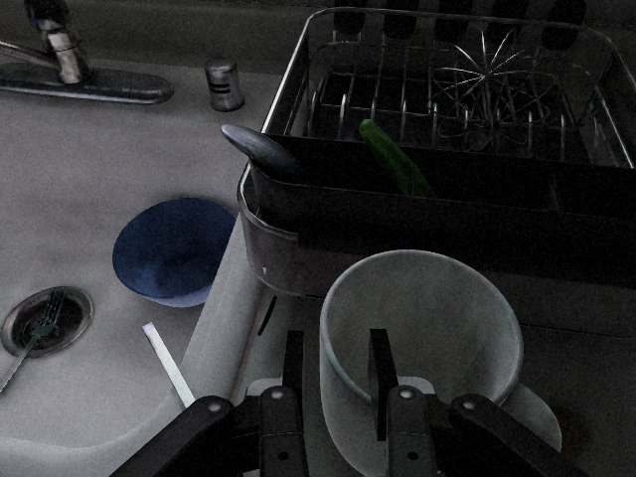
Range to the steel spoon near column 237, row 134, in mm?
Somewhere near 292 millimeters.
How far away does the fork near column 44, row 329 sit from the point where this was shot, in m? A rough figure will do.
The camera is 0.63 meters from the fork near column 44, row 329.
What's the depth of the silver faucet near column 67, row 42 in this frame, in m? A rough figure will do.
The depth is 0.57 meters.
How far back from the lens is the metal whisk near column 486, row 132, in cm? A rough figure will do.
It's 39 centimeters away.
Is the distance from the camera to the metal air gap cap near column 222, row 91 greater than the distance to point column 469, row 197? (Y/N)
Y
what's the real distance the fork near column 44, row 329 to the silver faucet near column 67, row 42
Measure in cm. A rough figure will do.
Straight line: 37 centimeters.
